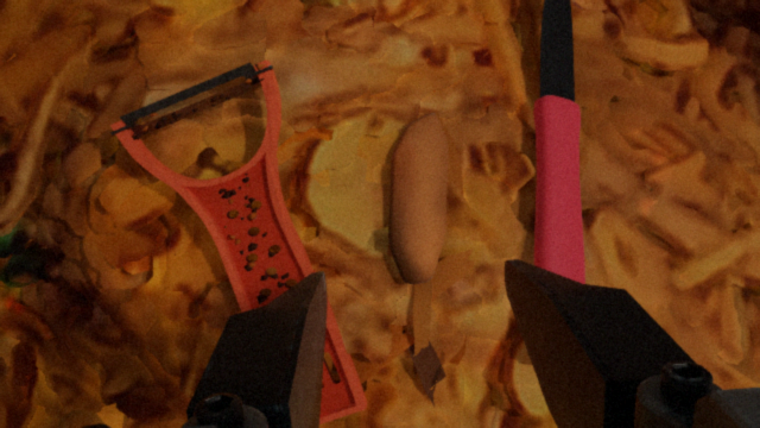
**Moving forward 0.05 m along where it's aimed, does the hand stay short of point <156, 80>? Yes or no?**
Yes

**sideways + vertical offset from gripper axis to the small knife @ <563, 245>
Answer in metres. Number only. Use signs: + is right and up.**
0.057, -0.021

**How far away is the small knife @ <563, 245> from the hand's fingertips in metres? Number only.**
0.098

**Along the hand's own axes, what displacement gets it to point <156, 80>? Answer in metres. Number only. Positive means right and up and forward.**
-0.077, 0.035, 0.079

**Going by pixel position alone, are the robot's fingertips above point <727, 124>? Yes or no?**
No

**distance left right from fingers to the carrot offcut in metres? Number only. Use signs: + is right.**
0.008

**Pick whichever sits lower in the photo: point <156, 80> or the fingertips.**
The fingertips

